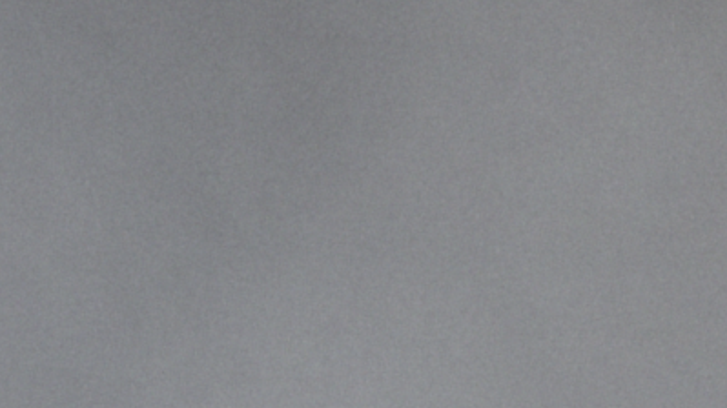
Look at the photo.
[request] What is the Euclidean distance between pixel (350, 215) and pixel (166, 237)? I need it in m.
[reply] 0.021 meters or so.
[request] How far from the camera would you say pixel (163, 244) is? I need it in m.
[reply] Somewhere near 0.183 meters.
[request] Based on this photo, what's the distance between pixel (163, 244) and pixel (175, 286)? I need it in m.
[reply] About 0.005 meters.
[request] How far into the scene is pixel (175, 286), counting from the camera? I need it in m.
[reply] Close to 0.184 meters.
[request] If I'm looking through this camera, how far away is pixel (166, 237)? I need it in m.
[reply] I'd estimate 0.183 meters.
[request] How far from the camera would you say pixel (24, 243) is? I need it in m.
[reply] I'd say 0.186 meters.
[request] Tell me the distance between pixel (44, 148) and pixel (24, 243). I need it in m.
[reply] They're about 0.011 meters apart.
